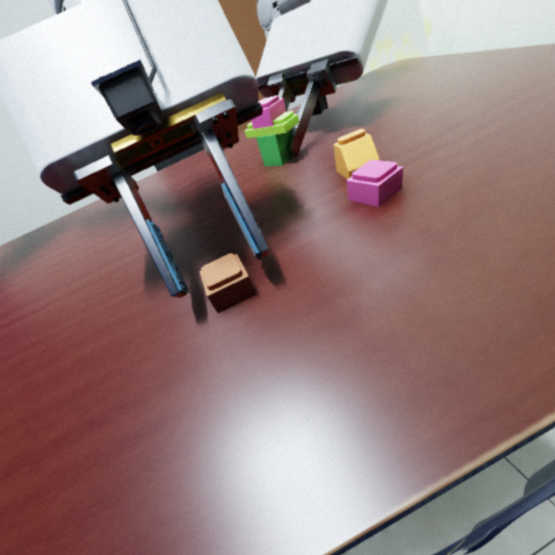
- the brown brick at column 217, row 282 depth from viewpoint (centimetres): 17.8
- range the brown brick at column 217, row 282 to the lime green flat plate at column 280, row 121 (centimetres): 24.0
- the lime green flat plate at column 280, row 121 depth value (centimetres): 32.5
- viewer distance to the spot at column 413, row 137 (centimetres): 31.4
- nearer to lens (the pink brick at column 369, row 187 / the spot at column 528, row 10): pink brick at column 369, row 187
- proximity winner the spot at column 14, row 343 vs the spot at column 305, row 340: spot at column 305, row 340
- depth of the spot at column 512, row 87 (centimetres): 33.9
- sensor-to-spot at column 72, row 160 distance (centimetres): 16.2
